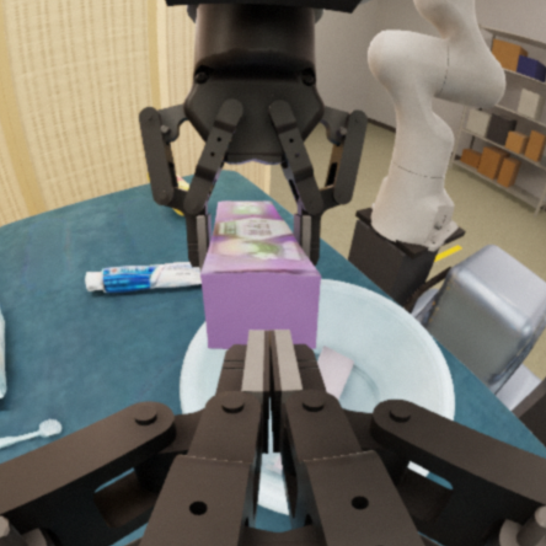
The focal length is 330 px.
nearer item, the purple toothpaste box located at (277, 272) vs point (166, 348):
The purple toothpaste box located at (277, 272)
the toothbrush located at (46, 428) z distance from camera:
269 millimetres
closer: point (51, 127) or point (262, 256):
Point (262, 256)
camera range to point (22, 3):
488 millimetres
